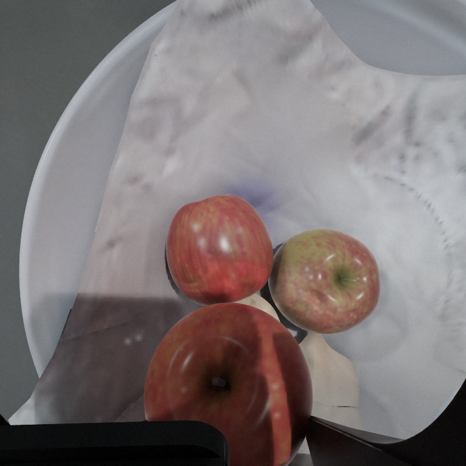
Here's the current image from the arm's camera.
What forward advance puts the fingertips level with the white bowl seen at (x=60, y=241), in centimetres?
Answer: I'd say 5.5 centimetres.
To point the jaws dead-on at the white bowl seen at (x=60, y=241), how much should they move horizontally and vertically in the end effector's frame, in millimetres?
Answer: You'd move 91 millimetres to the left and 72 millimetres up.
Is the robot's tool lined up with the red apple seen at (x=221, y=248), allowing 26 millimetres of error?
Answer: nope
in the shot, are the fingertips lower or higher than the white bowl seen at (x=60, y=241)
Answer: The fingertips are lower in the shot.
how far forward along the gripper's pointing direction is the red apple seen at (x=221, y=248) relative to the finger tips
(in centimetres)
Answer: About 6.5 centimetres, forward only.
